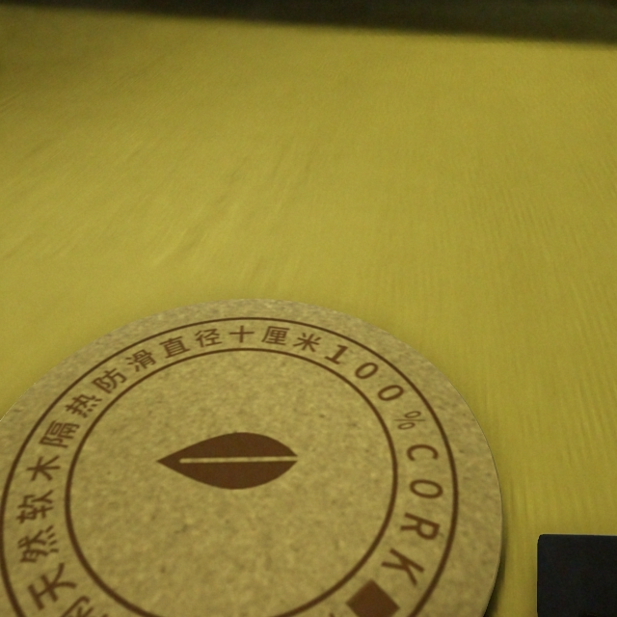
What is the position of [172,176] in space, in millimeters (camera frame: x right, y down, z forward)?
(-50, -48, 214)

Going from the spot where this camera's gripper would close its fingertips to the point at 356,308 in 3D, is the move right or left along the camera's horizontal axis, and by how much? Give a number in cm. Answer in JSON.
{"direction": "right", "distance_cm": 2.5}

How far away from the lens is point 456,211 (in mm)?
196

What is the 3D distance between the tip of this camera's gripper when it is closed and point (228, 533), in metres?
0.007

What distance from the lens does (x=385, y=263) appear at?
0.17 meters

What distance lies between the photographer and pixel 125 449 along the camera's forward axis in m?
0.11

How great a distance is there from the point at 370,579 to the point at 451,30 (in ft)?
1.19

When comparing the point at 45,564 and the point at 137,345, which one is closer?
the point at 45,564

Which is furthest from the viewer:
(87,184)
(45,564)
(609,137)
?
(609,137)

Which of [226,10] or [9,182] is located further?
[226,10]

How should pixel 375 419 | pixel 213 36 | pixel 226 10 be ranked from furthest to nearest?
pixel 226 10 > pixel 213 36 > pixel 375 419

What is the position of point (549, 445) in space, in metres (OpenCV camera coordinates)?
(0.050, 0.029, 0.122)

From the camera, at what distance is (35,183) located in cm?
20.9

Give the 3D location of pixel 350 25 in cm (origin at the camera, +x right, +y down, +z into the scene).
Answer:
(2.7, -18.4, 37.8)

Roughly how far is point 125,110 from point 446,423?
21.5cm

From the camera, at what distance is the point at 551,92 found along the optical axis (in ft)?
0.94

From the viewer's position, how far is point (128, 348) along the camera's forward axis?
0.440ft

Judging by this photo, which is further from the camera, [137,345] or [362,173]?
[362,173]

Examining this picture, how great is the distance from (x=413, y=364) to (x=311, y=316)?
1.10 inches

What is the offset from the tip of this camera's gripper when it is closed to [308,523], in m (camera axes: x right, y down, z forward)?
(0.012, -0.006, 0.006)

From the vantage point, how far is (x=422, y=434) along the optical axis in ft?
0.38

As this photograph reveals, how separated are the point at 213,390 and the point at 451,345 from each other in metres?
0.06

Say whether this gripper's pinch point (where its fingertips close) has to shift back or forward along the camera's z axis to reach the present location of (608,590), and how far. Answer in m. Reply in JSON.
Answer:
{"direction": "back", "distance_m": 0.022}

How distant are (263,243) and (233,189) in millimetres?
37

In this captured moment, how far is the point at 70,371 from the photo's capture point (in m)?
0.13

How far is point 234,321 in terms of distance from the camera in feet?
0.47
